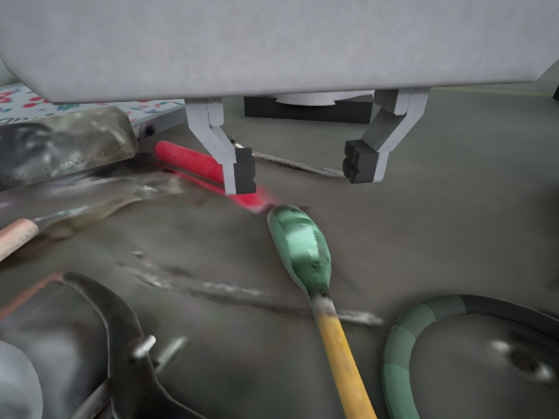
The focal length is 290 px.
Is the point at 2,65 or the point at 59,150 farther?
the point at 2,65

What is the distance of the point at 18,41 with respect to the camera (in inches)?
3.24

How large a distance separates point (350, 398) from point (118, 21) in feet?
0.439

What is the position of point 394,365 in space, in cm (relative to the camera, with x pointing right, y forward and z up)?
(4.4, 11.2, -5.9)

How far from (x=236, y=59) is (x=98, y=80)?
0.045m

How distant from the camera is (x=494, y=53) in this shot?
11.1cm

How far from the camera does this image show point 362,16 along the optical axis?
97 millimetres

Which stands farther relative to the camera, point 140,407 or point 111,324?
point 111,324

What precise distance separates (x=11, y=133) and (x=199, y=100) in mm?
132

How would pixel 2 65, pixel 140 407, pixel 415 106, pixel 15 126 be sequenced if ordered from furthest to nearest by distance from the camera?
pixel 2 65
pixel 15 126
pixel 415 106
pixel 140 407

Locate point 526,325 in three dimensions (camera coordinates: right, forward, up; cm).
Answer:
(10.9, 13.1, -5.1)

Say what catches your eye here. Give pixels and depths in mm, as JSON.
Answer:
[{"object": "green black ring", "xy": [398, 415], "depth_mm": 98}, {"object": "mottled tube", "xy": [8, 156], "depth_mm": 159}, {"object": "red handle grip", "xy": [207, 168], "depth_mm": 242}, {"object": "green yellow screwdriver", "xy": [289, 232], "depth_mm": 155}, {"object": "thin grey rod", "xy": [260, 156], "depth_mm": 285}]

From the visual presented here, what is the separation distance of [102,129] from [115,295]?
11.4cm

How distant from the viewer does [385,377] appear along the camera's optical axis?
0.357 feet

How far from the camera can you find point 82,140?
0.175 metres

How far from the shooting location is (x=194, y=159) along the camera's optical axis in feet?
0.822

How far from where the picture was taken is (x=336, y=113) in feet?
1.261

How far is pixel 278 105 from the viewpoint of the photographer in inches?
15.58
